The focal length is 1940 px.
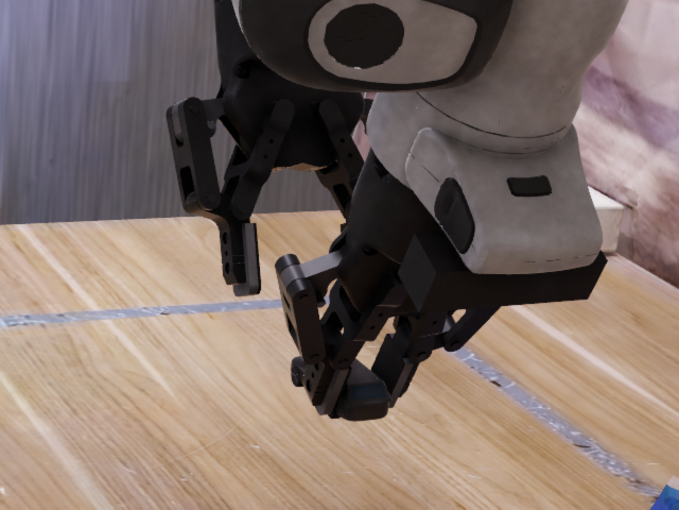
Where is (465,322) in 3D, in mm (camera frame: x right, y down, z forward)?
(64, 34, 990)

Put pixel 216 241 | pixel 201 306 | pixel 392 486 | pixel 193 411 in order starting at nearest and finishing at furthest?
1. pixel 392 486
2. pixel 193 411
3. pixel 201 306
4. pixel 216 241

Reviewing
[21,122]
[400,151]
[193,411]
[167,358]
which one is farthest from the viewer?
[21,122]

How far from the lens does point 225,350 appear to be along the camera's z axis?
4.709 ft

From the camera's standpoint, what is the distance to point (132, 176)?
301.3 centimetres

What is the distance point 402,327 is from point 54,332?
497mm

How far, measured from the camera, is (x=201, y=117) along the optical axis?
1013mm

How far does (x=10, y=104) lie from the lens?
2.881 metres

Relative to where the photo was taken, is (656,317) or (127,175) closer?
(656,317)

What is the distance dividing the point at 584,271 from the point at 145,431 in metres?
0.480

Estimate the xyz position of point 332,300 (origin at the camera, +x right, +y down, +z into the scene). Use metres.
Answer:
(-0.003, 0.023, 0.975)

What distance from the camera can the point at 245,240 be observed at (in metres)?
1.020

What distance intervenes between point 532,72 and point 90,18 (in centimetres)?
213.3

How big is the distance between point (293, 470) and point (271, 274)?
376 mm

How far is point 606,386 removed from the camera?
144.6 cm

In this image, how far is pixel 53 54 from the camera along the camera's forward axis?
2.887 m

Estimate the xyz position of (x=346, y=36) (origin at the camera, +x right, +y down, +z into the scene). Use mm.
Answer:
(3, -88, 780)

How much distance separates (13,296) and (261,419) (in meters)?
0.274

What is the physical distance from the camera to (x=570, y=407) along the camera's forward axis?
4.590ft

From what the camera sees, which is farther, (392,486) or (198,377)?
(198,377)

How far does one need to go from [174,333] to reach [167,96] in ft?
5.163

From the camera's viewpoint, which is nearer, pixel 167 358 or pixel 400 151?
pixel 400 151

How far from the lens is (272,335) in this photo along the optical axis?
1474 mm
